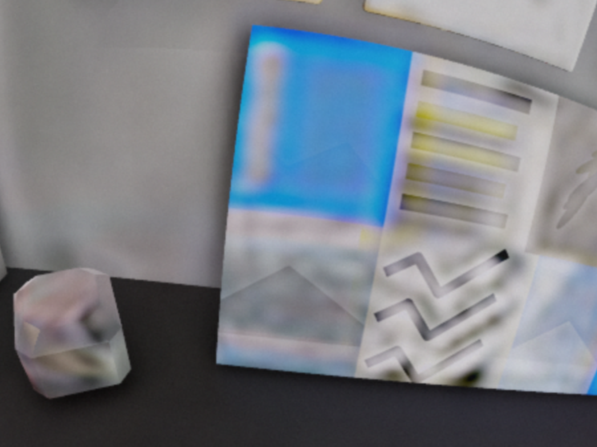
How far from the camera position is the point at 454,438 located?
0.572 feet

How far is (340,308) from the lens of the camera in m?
0.186

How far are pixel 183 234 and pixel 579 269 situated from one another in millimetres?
181

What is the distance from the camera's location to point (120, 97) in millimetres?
178

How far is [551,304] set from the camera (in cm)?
18.9

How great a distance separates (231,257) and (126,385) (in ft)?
0.224

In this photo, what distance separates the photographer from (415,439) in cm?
17.2

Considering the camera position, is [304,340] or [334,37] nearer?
[334,37]

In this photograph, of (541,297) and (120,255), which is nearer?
(541,297)

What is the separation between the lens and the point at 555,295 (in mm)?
188

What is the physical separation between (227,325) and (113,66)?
0.376 feet

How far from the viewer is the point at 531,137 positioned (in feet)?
0.561

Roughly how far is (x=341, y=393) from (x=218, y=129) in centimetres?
12.1

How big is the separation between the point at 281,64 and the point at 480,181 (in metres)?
0.087

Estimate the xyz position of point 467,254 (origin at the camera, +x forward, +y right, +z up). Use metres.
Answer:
(0.182, 0.068, -0.011)

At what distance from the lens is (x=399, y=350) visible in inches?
7.55

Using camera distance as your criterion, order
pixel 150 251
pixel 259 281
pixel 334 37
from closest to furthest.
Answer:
pixel 334 37
pixel 259 281
pixel 150 251

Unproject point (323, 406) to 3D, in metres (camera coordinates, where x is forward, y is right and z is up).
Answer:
(0.181, 0.010, -0.074)

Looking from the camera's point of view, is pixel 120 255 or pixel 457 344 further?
pixel 120 255

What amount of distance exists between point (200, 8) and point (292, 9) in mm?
33

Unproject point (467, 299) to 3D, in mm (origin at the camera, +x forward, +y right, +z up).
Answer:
(187, 71, -30)

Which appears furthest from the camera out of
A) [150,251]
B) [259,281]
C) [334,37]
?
[150,251]

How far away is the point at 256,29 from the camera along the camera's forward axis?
16.0cm
